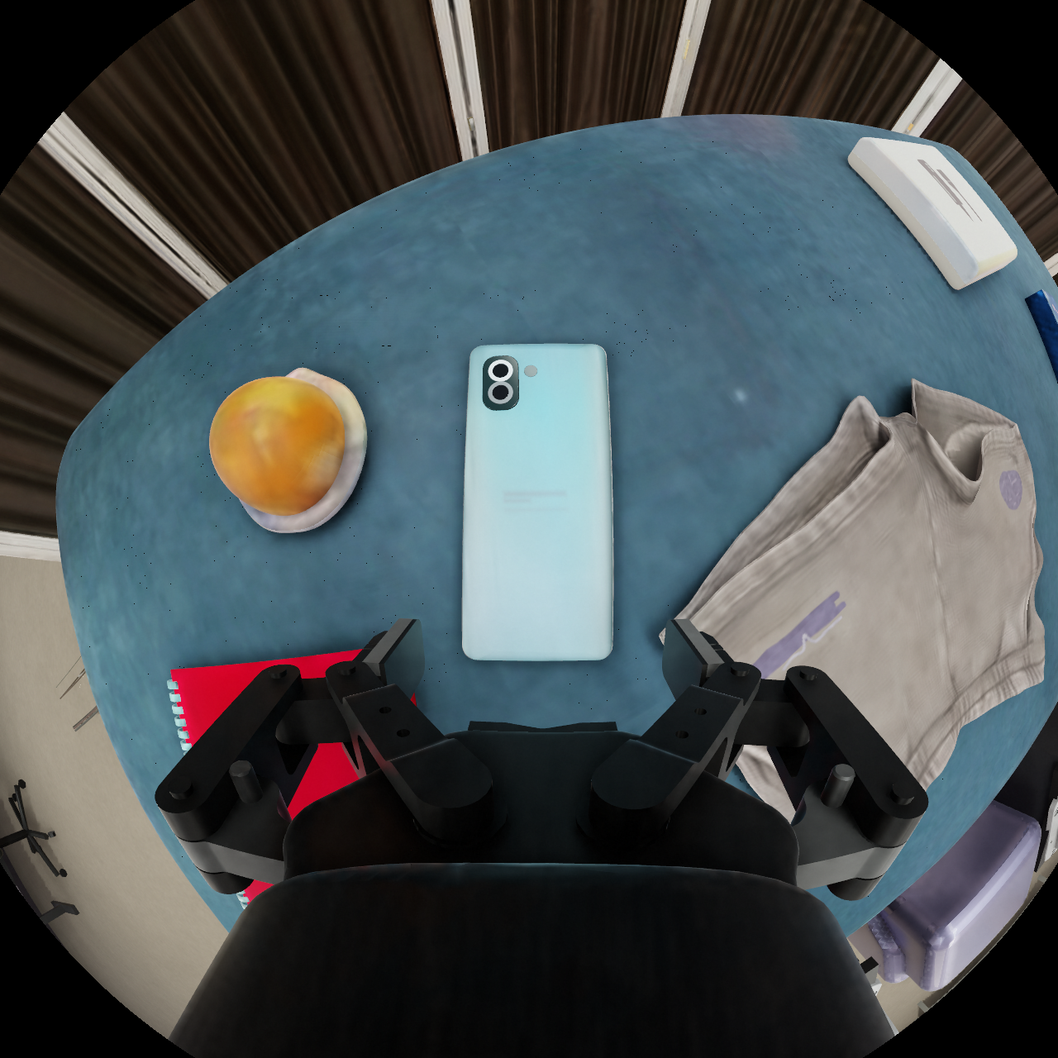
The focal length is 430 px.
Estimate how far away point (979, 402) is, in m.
0.211
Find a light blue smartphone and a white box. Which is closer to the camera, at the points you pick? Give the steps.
Light blue smartphone: pixel (526, 446), depth ≈ 20.7 cm
White box: pixel (860, 169), depth ≈ 23.0 cm
Comparison: 20.7 < 23.0
Closer: light blue smartphone
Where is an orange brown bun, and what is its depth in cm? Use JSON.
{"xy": [281, 459], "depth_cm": 17.2}
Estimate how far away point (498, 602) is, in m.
0.200
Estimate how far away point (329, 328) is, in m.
0.228
